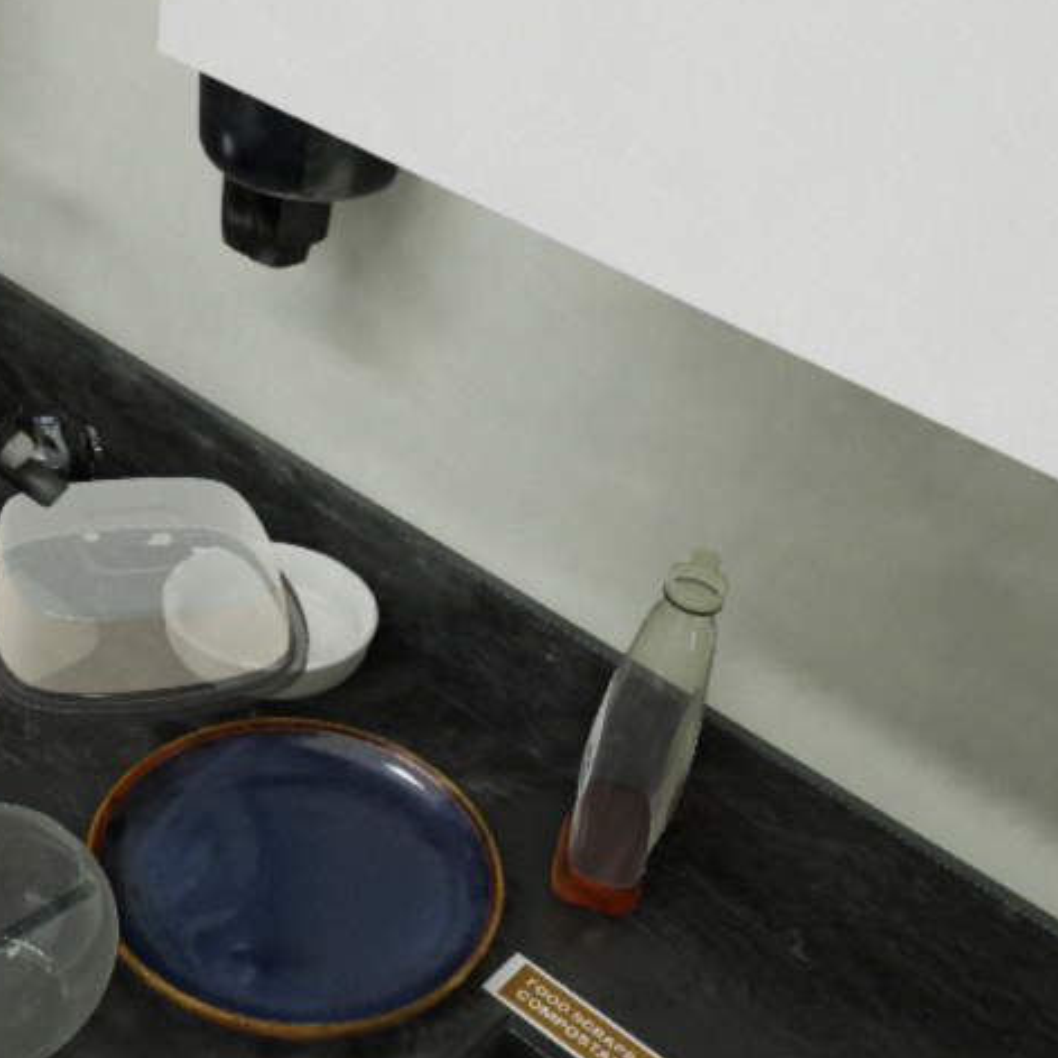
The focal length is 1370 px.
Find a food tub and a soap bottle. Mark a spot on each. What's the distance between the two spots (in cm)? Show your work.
Food tub: pixel (97, 601), depth ≈ 69.3 cm
Soap bottle: pixel (615, 783), depth ≈ 72.6 cm
Offset across the image ≈ 28.2 cm
Depth offset = 72.6 - 69.3 = 3.3 cm
Total distance = √(offset across the image² + depth offset²) = √(28.2² + 3.3²) = 28.4 cm
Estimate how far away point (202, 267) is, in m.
0.93
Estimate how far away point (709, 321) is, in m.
0.71
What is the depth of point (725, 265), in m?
0.34
